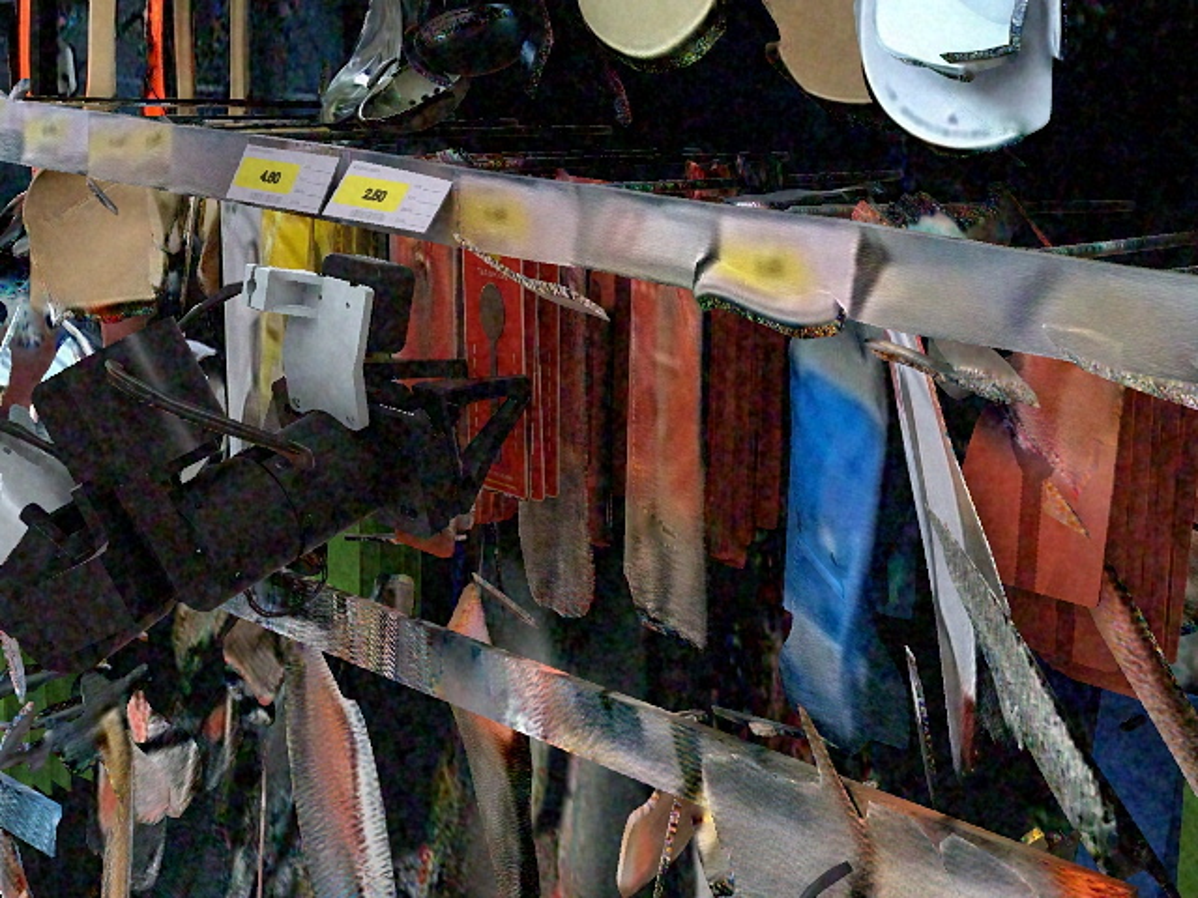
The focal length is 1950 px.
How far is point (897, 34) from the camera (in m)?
0.825
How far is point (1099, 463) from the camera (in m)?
0.800
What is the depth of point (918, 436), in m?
0.855
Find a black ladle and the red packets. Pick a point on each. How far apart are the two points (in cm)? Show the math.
Black ladle: at (483, 30), depth ≈ 93.7 cm
Red packets: at (684, 403), depth ≈ 97.8 cm
Offset across the image ≈ 20.3 cm
Depth offset = 97.8 - 93.7 = 4.1 cm
Straight-line distance = √(offset across the image² + depth offset²) = √(20.3² + 4.1²) = 20.7 cm
